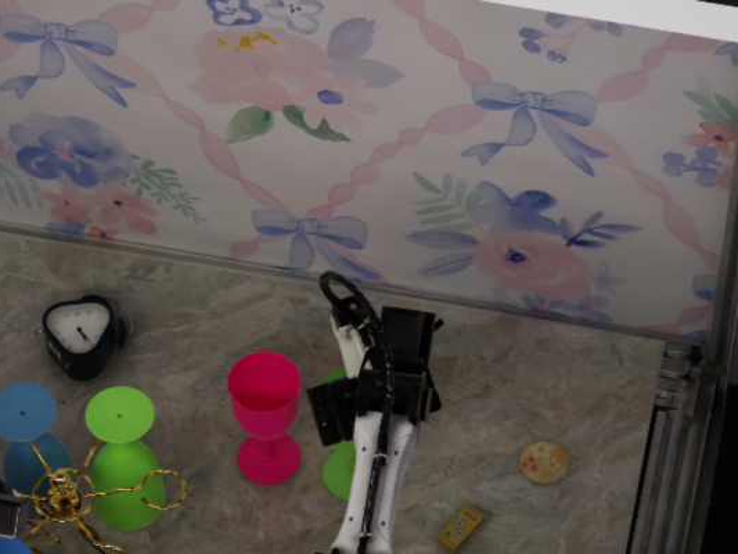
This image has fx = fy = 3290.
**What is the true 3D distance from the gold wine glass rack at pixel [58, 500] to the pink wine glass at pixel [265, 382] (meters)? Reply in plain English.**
That's roughly 0.39 m.

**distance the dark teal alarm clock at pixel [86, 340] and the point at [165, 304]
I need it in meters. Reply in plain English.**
Roughly 0.13 m in a straight line.

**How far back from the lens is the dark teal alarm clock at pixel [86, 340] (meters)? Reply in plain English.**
Close to 3.93 m.

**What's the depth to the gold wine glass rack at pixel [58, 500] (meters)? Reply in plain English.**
Estimated at 3.51 m.

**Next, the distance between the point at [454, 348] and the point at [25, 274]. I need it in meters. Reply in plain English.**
I'd say 0.54 m.

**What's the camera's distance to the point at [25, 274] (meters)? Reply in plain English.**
Estimated at 4.04 m.

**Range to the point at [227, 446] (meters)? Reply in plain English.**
Depth: 3.90 m.

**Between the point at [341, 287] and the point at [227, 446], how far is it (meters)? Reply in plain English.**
Approximately 0.26 m.

